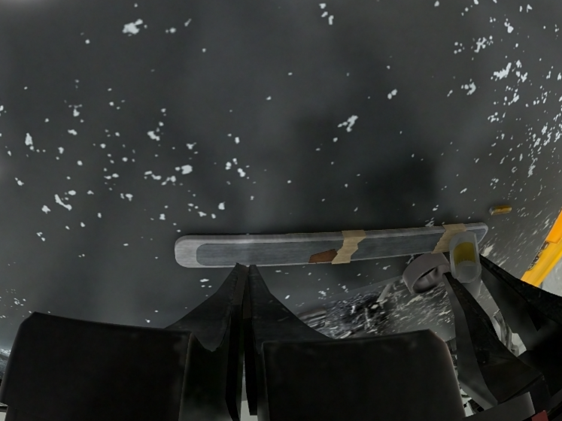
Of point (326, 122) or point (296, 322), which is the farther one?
point (326, 122)

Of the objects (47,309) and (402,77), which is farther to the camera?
(47,309)

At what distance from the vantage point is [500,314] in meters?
0.408

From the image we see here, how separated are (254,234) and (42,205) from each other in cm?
10.0

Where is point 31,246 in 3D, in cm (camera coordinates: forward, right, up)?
(13.0, -12.7, -2.1)

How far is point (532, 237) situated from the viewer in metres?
0.238

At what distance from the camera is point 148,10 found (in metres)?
0.081

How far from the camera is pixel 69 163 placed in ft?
0.354

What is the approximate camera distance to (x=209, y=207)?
0.449 feet

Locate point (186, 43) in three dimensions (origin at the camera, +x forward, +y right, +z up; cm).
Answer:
(9.1, -3.0, 5.3)

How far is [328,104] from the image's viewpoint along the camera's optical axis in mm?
116

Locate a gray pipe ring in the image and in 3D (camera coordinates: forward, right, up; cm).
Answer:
(411,271), at (19.8, 8.5, -4.0)

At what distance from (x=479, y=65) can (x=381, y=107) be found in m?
0.055

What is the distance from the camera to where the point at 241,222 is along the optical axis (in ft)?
0.479

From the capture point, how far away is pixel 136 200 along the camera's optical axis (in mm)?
126

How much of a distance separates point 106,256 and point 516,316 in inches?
9.26

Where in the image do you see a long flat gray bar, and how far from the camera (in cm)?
(337, 245), 16.3 cm

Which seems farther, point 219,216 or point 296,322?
point 219,216

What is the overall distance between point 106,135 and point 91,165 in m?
0.015
